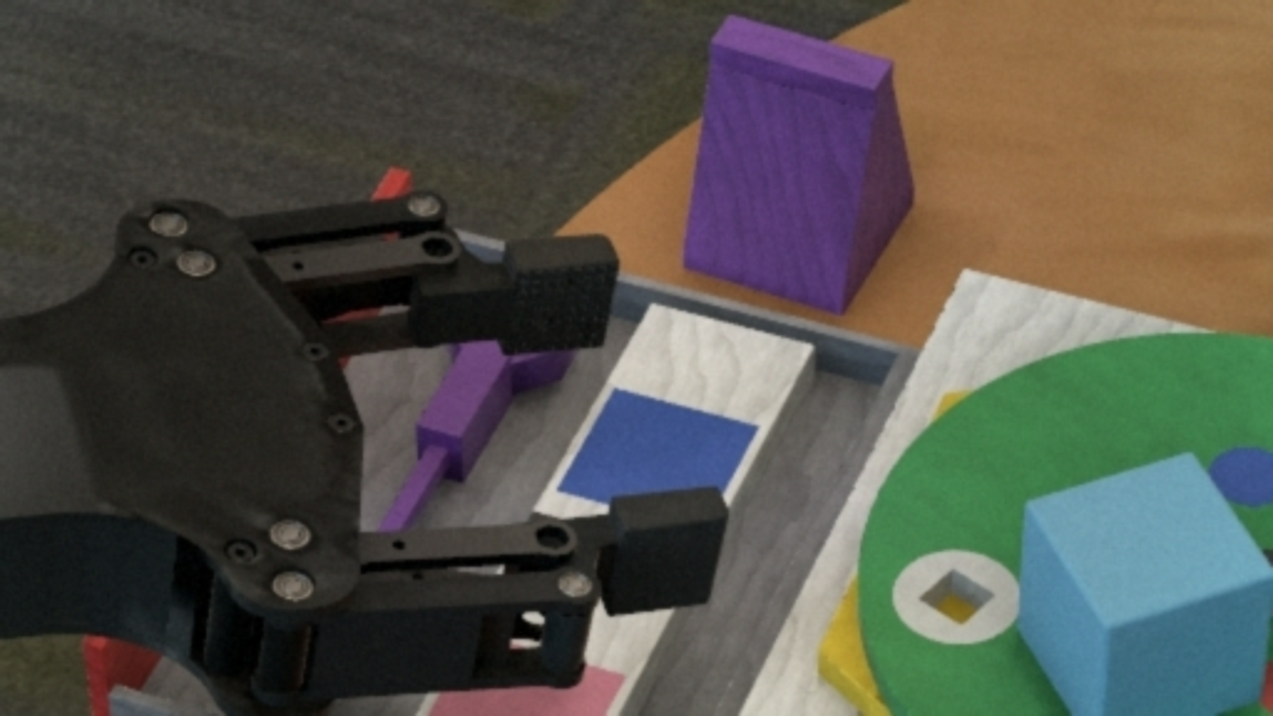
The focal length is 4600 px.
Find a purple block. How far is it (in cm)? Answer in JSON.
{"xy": [821, 133], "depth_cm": 92.3}
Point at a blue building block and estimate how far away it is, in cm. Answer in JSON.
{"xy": [1157, 600], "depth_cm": 71.0}
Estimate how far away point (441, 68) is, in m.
2.204
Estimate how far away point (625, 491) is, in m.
0.811
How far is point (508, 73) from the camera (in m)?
2.201
